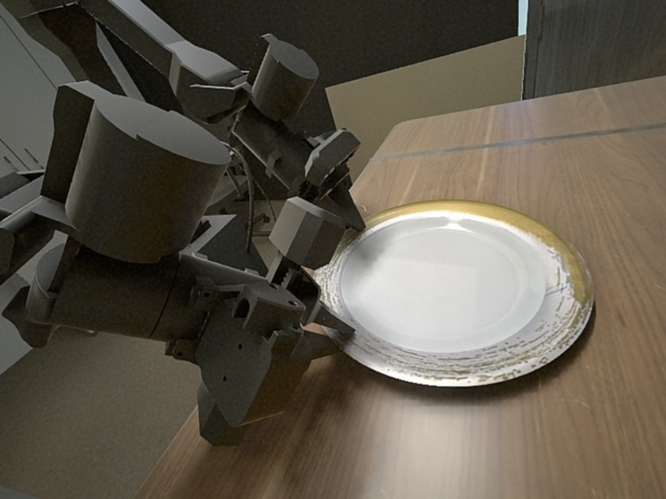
### Kindly provide the distance between the white plate at column 466, row 316 and pixel column 354, row 485. (Unit: mm) Digits only.
160

### Tell me how far into the scene pixel column 183, row 321 sits, measured from the camera. (Unit: mm) Digits only.
174

### distance from pixel column 183, row 321 to pixel column 499, row 320? (Unit: mm) Digits only.
246

### Say how far pixel column 427, row 408 is from pixel column 489, row 478. (Unit: mm) Digits only.
53

### Quick one: the white plate at column 466, row 316 or pixel column 167, row 407, which is farther out from the camera?
pixel column 167, row 407

